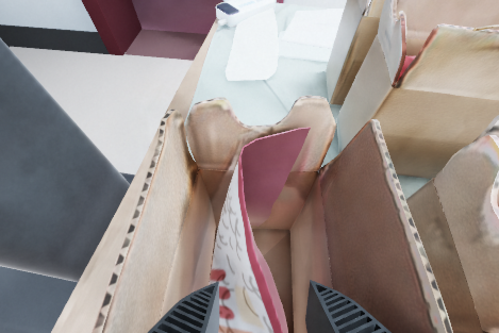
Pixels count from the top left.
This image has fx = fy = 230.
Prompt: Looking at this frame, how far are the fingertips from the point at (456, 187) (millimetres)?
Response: 147

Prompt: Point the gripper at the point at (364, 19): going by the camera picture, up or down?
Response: up

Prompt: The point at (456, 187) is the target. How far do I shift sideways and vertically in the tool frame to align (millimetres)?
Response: 130 to the right and 44 up

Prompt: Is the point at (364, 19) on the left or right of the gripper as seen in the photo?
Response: right

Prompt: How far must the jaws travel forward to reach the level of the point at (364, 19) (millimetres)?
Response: 257

